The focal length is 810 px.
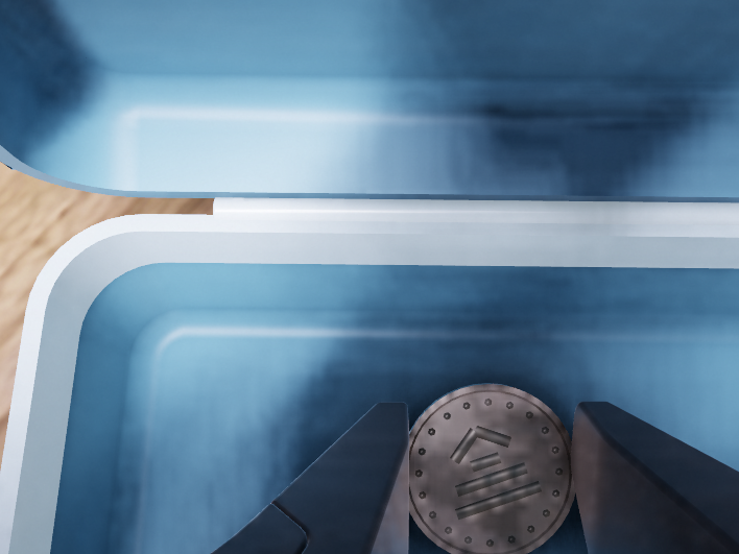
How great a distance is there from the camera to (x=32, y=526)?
103mm

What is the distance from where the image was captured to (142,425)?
0.129 metres

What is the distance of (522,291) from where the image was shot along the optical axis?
0.125 m

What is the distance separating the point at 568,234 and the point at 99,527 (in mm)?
80

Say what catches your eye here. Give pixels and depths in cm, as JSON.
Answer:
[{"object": "coin", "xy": [473, 479], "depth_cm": 10.9}]

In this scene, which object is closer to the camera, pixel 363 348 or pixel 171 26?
pixel 171 26

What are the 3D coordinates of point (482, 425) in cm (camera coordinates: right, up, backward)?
(1.5, -2.0, -10.9)

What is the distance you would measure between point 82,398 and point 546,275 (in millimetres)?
71

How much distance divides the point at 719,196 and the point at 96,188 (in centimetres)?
8.3

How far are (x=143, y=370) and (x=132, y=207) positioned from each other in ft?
0.104

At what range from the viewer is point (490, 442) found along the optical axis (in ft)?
0.358

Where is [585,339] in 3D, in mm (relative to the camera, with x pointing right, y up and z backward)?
(36, -10, -132)

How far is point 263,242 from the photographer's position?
113mm

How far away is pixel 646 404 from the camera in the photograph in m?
0.128

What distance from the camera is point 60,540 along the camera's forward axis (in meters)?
0.110

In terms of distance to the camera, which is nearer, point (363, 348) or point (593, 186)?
point (593, 186)

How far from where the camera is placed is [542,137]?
0.108 meters

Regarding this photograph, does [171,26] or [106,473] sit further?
[106,473]
